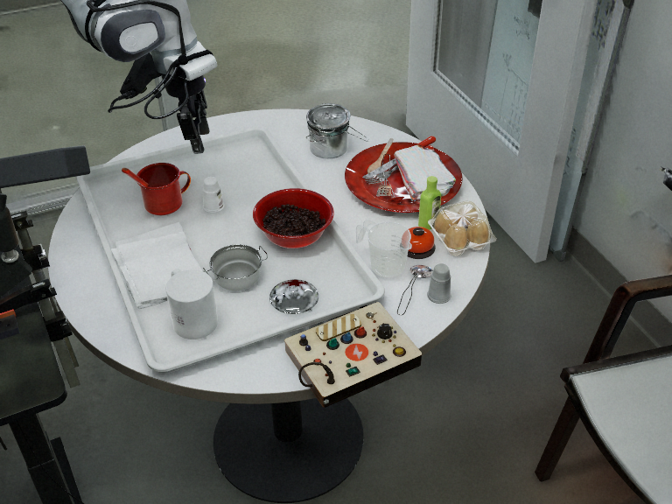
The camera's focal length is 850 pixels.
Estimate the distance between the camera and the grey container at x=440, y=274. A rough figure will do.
1.5 metres or so.
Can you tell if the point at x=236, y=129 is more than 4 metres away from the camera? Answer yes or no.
no
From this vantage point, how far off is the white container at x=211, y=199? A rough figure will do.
The depth is 1.8 metres.
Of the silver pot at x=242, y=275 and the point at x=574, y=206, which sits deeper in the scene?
The point at x=574, y=206 is the more distant one.
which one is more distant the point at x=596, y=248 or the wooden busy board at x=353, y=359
The point at x=596, y=248 is the more distant one.
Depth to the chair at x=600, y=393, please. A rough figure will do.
1.8 metres or so.
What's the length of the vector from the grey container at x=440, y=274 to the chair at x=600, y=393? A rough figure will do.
0.5 metres
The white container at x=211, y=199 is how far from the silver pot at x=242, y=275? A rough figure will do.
Around 0.2 metres.
